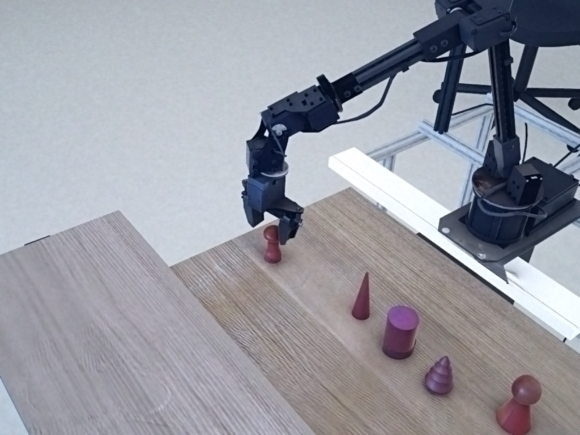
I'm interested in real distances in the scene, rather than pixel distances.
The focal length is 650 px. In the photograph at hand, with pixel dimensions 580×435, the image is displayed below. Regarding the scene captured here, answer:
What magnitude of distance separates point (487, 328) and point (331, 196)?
0.333 m

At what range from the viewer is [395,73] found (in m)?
0.780

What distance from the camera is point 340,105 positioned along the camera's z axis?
77.7 cm

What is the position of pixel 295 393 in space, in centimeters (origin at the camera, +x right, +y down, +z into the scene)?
(0.6, 20.4, 75.3)

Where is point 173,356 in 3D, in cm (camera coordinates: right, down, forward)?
(-11.3, 13.4, 62.8)

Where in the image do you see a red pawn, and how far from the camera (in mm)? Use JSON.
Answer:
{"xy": [507, 417], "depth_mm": 720}

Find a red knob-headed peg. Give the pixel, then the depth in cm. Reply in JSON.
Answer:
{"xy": [271, 256], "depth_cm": 91.5}

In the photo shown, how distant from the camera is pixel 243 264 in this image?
918 millimetres

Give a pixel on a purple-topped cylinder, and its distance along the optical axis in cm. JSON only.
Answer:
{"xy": [396, 320], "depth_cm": 77.4}

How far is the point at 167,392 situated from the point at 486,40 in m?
0.511

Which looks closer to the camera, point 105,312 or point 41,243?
point 105,312

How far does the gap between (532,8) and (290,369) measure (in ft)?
6.890

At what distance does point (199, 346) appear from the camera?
2.094ft

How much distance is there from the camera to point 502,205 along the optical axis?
927 millimetres

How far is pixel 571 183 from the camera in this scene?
1027 mm

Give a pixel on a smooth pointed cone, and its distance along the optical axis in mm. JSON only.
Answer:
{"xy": [362, 308], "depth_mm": 835}

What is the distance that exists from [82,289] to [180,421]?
7.94 inches

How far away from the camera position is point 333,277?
2.971 feet

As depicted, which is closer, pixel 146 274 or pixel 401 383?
pixel 146 274

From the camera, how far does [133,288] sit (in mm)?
697

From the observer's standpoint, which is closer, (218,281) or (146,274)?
(146,274)
